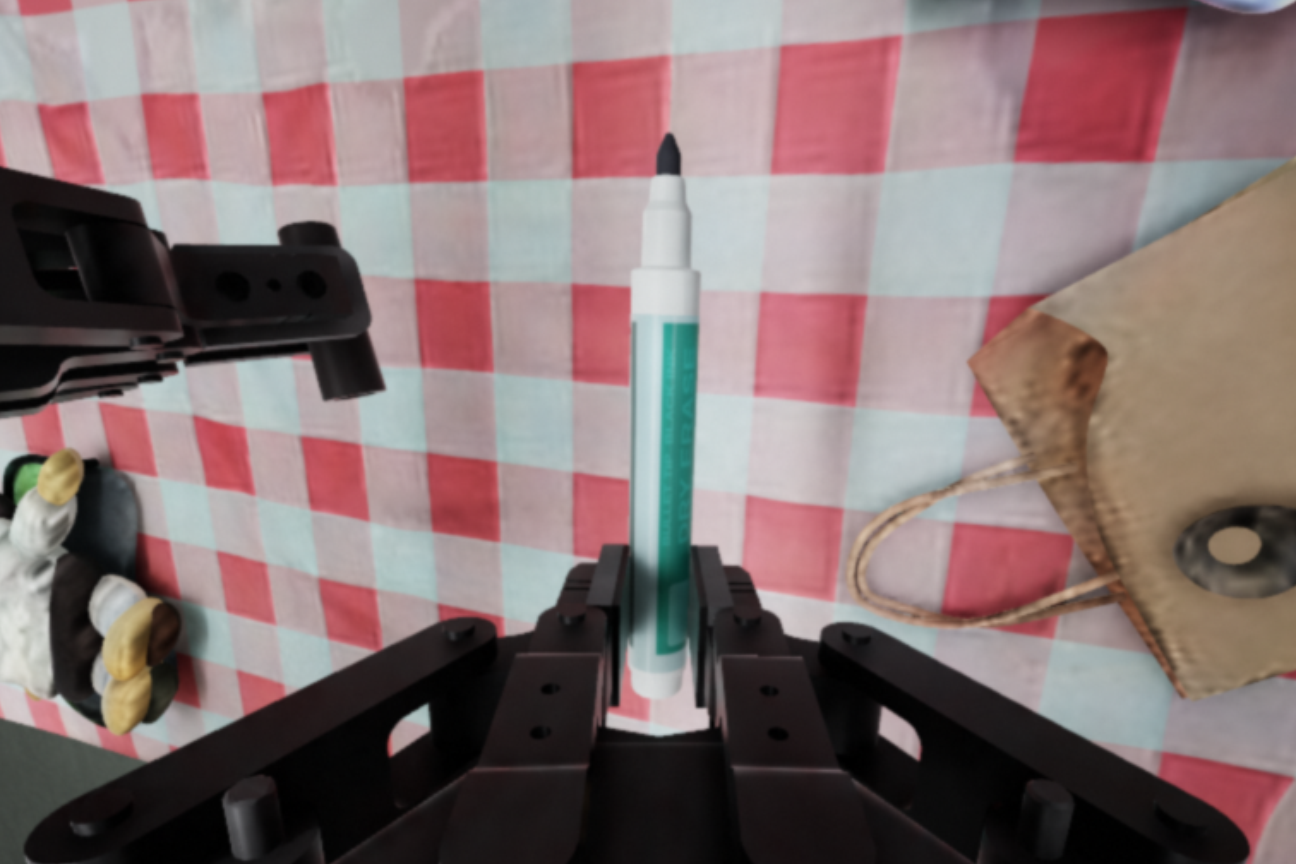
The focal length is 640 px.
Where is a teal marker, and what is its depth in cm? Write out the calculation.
Location: (662, 378)
Edges: (659, 699), (668, 132)
Span in pixels = sqrt((668 - 659)**2 + (699 - 132)**2) = 567 px
Actual span ~ 12.6 cm
Distance from the camera = focal length * actual span / span in pixels = 640 * 12.6 / 567 = 14.2 cm
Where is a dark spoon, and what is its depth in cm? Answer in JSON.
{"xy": [1295, 530], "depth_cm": 20.1}
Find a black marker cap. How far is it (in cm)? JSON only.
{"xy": [336, 366], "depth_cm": 16.8}
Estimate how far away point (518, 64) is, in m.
0.26
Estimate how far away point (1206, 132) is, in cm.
19.2
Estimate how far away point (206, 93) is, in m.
0.31
